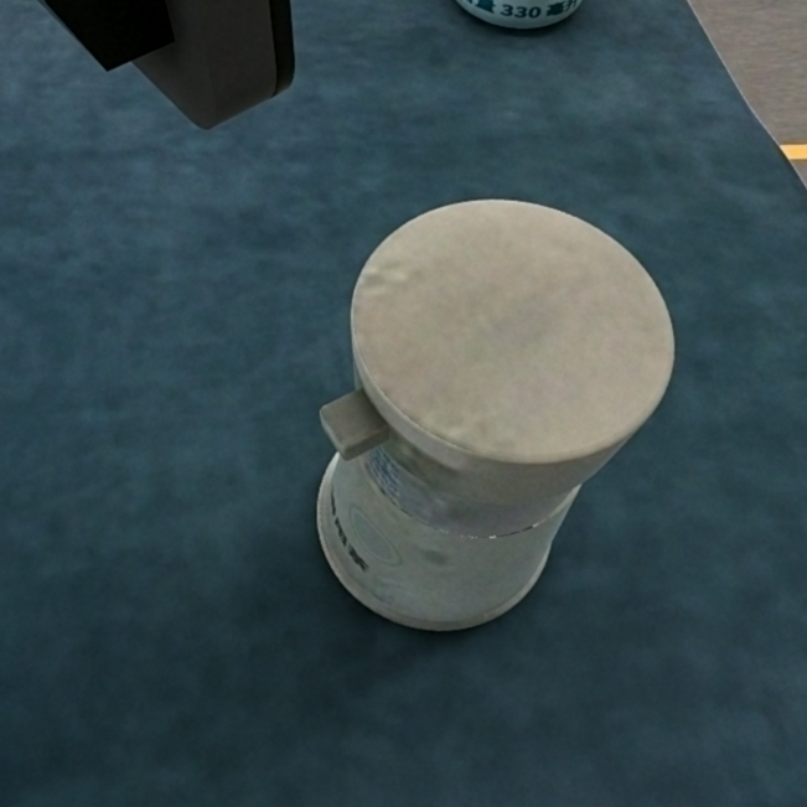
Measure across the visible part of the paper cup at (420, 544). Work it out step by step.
Physical size ≈ 6.7 cm
Edges: (318, 531), (545, 562)
Apparent size = √((545 − 318)² + (562 − 531)²) = 229 px
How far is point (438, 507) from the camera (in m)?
0.129
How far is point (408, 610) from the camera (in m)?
0.188
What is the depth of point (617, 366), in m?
0.108
